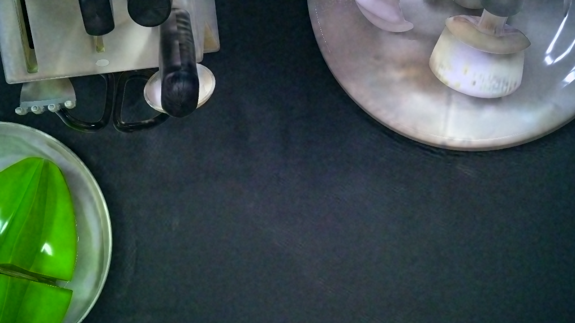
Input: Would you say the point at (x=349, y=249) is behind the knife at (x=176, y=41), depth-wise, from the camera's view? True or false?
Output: true
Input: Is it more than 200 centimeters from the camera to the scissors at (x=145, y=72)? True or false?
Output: false
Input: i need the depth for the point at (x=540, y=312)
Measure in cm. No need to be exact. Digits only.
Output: 80
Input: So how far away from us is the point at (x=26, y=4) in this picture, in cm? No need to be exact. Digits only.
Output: 70
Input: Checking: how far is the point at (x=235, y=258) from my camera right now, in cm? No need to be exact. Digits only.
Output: 80
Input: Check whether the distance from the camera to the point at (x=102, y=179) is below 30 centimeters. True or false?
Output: false
